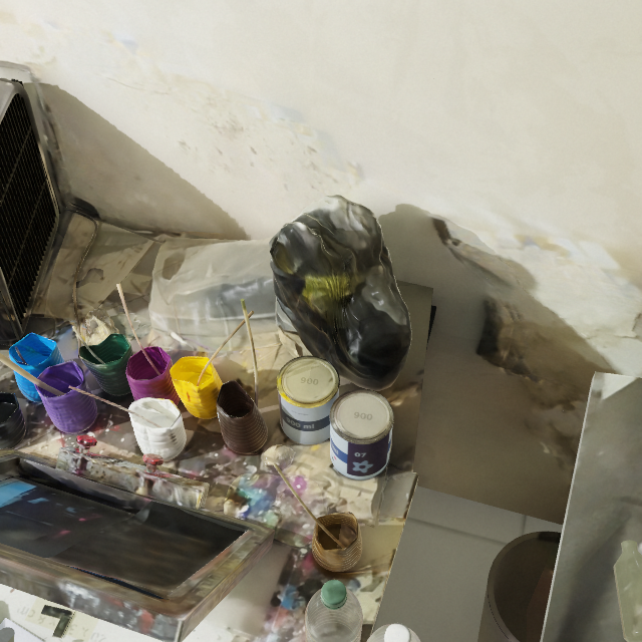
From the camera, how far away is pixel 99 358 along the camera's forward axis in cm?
137.1

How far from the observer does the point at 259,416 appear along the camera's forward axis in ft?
4.14

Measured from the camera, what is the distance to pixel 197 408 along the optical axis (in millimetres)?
1320

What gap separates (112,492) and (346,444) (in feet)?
1.18

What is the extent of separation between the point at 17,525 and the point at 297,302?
52.7 centimetres

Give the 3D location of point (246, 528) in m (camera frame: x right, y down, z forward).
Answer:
(-0.108, 0.299, 1.168)

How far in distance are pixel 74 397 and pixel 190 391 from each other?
0.586 feet

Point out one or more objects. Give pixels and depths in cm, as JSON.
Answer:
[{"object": "stirring stick", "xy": [4, 361], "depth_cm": 122.0}]

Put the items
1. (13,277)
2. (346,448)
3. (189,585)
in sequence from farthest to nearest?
(13,277) > (346,448) > (189,585)

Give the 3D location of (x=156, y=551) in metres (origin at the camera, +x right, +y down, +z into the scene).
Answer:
(-0.217, 0.305, 1.070)

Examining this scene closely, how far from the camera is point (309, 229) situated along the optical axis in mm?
1233

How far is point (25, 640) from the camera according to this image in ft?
3.66

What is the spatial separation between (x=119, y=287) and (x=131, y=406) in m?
0.19

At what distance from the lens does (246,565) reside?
1.05 m

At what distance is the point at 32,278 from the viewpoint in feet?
4.93

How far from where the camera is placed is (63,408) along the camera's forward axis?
1271 millimetres

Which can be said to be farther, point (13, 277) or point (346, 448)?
point (13, 277)

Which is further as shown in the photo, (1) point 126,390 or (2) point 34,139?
(2) point 34,139
